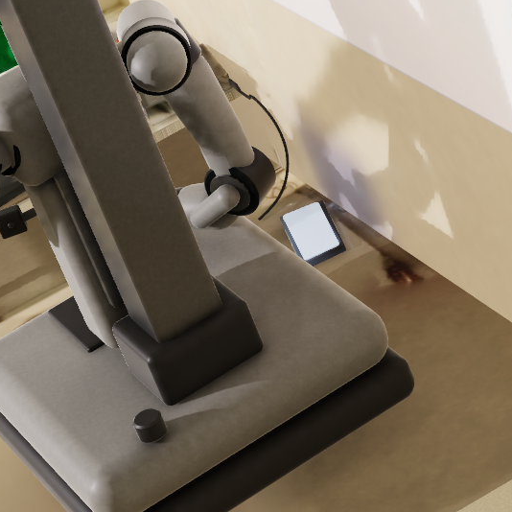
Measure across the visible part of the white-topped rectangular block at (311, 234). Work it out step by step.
Actual span ≈ 7.7 cm
Edges: (291, 244), (334, 223)
Apparent span = √((334 - 291)² + (244 - 223)²) = 48 px
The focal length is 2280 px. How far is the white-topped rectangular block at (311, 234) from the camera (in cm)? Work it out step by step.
Depth = focal length × actual span / apparent span = 2280 × 7.7 / 48 = 365.8 cm
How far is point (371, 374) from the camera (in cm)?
313.3
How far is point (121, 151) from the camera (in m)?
2.901
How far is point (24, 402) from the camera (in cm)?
318.8
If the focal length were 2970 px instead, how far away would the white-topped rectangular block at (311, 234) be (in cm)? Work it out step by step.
Depth = focal length × actual span / apparent span = 2970 × 7.7 / 48 = 476.4 cm
